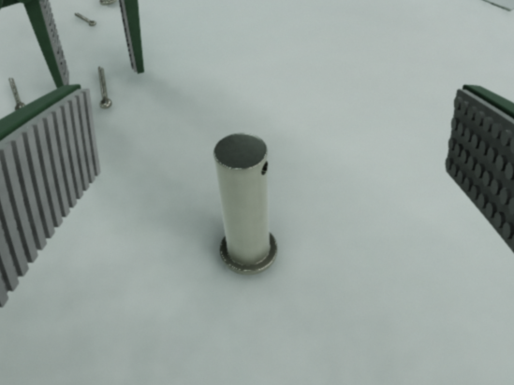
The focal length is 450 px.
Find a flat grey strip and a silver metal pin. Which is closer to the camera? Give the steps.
Flat grey strip: at (511, 2), depth ~ 41.1 cm
Silver metal pin: at (246, 185), depth ~ 16.3 cm
Depths: 16.3 < 41.1
Answer: silver metal pin
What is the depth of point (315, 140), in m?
0.26
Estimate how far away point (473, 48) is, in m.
0.34
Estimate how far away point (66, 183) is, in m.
0.09
